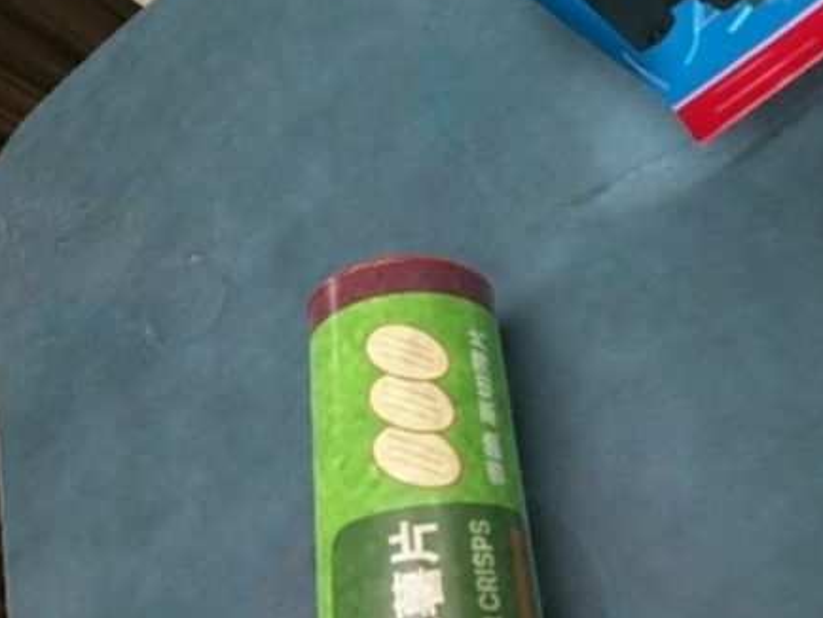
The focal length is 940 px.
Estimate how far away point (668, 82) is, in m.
0.319
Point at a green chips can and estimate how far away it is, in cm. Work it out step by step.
Pixel: (410, 370)
Opposite edges: (314, 497), (522, 490)
Size in pixels = √((522 − 314)² + (497 − 490)²) = 208 px
True size ≈ 6.2 cm
Distance from the camera = focal length × true size / size in pixels = 940 × 6.2 / 208 = 28.0 cm
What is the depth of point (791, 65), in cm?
31.1
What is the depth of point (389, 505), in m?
0.264
